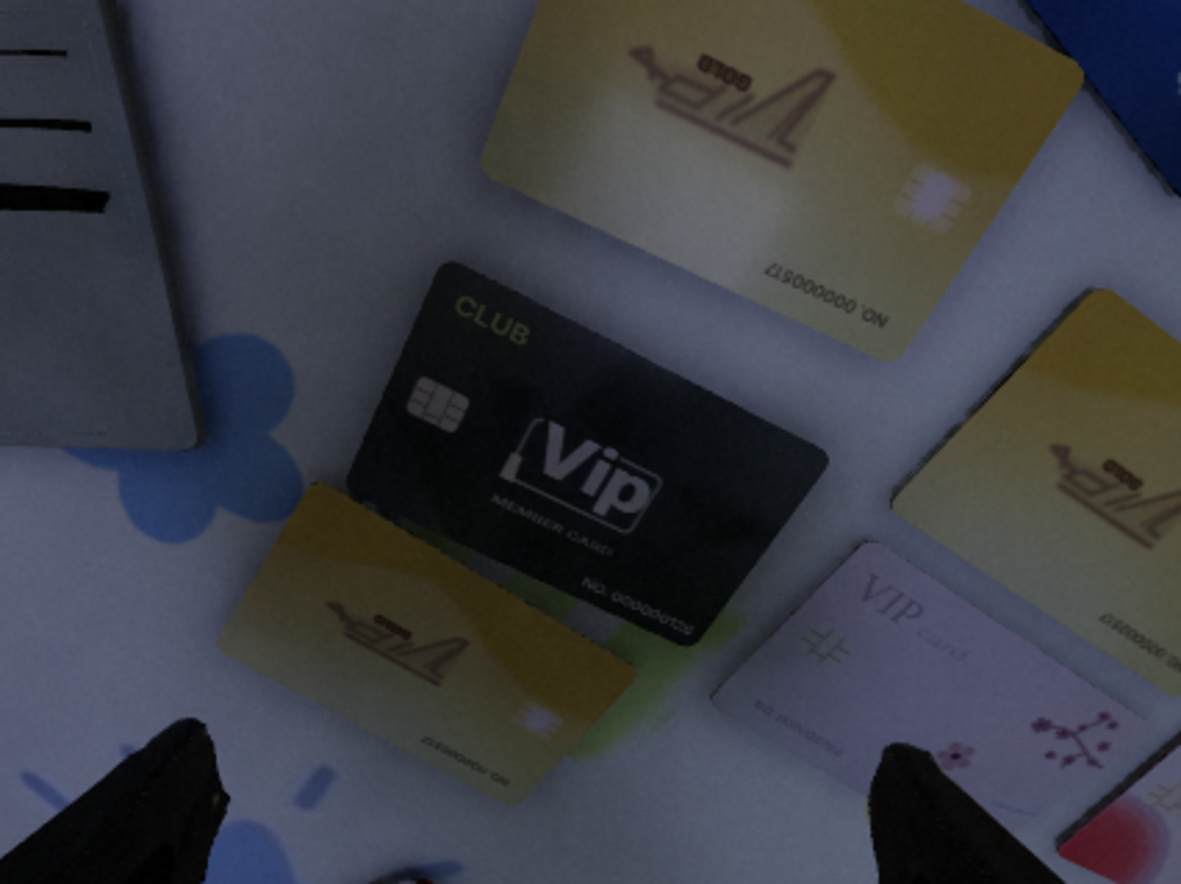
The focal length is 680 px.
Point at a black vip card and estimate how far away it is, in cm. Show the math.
Position in the image: (655, 453)
Opposite edges: (393, 372), (762, 556)
Size in pixels = sqrt((762 - 393)**2 + (556 - 372)**2) = 412 px
Real size ~ 8.5 cm
Depth = focal length * real size / size in pixels = 680 * 8.5 / 412 = 14.0 cm
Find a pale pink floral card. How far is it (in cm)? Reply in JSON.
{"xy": [943, 652], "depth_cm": 15.1}
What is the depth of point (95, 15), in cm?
11.2
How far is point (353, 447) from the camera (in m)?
0.144
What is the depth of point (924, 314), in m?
0.125
